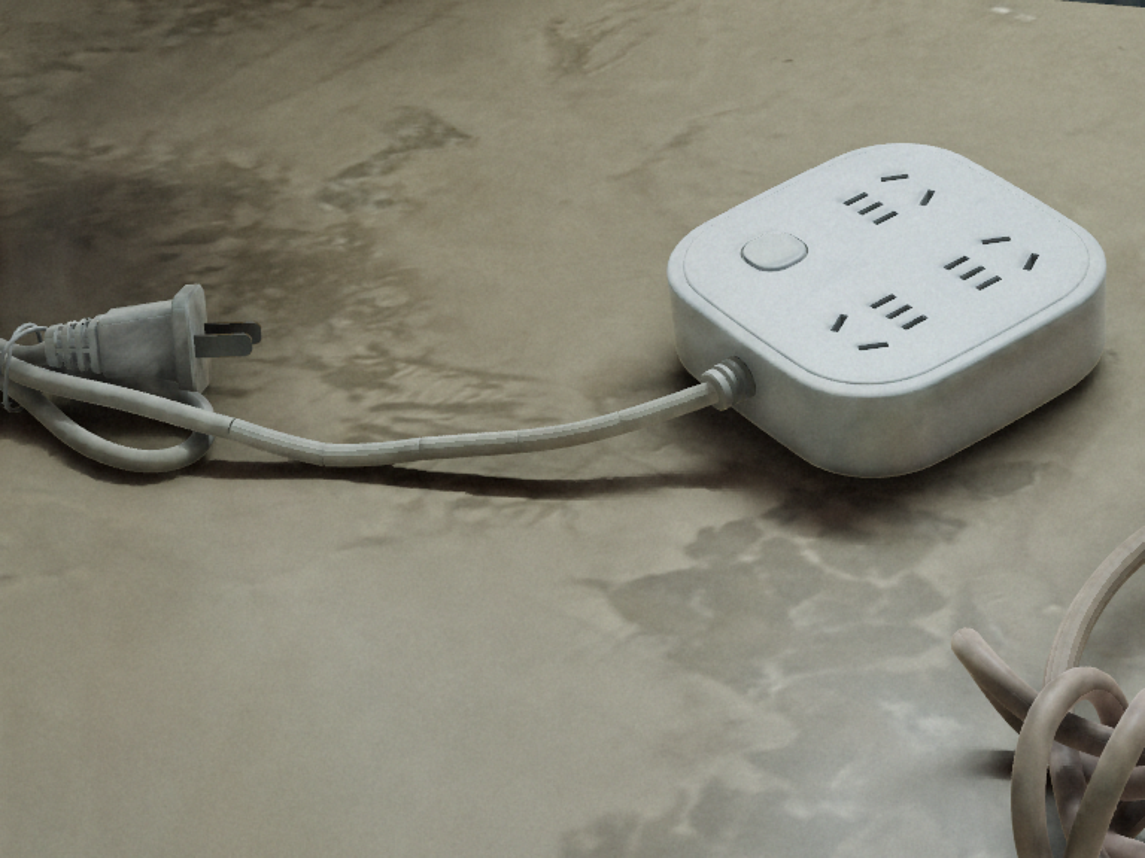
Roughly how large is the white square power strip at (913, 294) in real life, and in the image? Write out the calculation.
Real size ≈ 10.8 cm
Endpoints: (718, 395), (1065, 216)
Apparent size = √((1065 − 718)² + (395 − 216)²) = 390 px
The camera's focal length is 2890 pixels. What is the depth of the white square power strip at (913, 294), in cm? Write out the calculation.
Depth = focal length × real size / apparent size = 2890 × 10.8 / 390 = 80.0 cm
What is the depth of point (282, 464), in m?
0.773
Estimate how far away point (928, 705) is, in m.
0.674
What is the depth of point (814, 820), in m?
0.650
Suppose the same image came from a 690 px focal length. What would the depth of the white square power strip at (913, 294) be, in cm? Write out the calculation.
Depth = focal length × real size / apparent size = 690 × 10.8 / 390 = 19.1 cm
